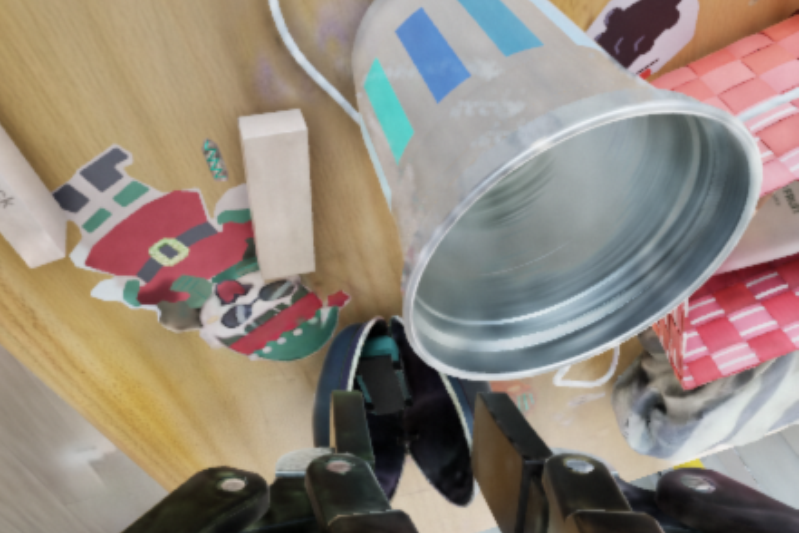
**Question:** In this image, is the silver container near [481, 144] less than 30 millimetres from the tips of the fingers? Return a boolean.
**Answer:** false

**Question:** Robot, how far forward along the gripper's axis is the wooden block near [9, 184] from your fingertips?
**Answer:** 93 millimetres

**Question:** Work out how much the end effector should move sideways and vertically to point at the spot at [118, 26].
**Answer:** 87 millimetres left, then 101 millimetres up

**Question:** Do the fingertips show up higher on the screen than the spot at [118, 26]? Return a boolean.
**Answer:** false

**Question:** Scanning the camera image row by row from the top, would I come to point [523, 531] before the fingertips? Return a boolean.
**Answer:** false

